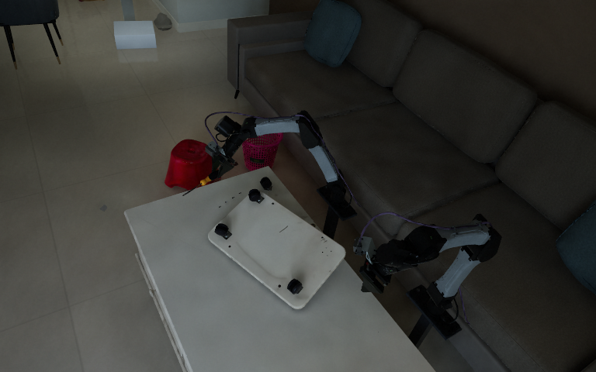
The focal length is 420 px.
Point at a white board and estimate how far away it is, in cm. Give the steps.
Location: (289, 249)
Edge pixels: (252, 275), (299, 217)
Apparent span = √((299 − 252)² + (275 − 217)²) = 75 px
True span ≈ 29.9 cm
Depth = focal length × true span ÷ apparent span = 420 × 29.9 ÷ 75 = 167.4 cm
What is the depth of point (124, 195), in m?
2.366
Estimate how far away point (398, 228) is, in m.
1.918
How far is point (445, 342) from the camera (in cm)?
192.2
